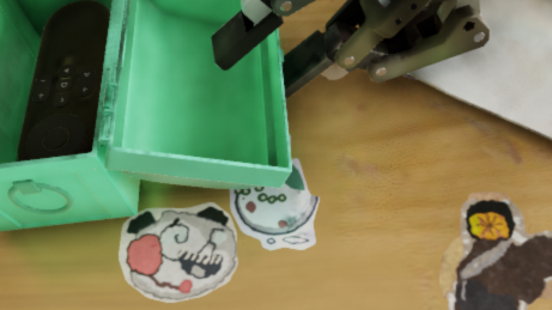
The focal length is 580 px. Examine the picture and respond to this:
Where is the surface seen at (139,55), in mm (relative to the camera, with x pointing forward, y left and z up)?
(293, 69, 50)

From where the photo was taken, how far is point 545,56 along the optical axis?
28.3 cm

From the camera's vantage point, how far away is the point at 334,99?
302mm

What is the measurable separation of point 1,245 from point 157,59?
120mm

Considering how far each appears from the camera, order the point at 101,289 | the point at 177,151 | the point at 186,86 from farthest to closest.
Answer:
the point at 186,86
the point at 177,151
the point at 101,289

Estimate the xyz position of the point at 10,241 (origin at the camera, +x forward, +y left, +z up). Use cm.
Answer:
(27.8, 12.8, -4.1)

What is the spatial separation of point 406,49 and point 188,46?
117 mm

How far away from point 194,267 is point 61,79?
4.65 inches

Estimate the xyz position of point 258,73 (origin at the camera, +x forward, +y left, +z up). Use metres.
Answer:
(0.295, 0.009, 0.041)

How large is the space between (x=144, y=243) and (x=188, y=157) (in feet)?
0.197

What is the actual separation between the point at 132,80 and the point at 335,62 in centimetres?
9.8

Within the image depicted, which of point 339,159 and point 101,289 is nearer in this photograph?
point 101,289

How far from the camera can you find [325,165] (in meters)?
0.281

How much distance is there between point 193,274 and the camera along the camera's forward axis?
257 mm

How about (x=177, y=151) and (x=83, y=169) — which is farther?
(x=177, y=151)

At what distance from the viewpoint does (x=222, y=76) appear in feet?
1.028

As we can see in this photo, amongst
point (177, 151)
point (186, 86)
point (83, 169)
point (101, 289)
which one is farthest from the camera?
point (186, 86)

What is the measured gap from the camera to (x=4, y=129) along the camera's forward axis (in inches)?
11.49

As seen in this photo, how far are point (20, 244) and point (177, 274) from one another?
0.081m

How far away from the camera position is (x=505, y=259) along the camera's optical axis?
24.5 centimetres

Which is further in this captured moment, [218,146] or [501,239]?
[218,146]

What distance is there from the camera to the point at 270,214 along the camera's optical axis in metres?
0.269

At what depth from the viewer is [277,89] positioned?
0.275 meters
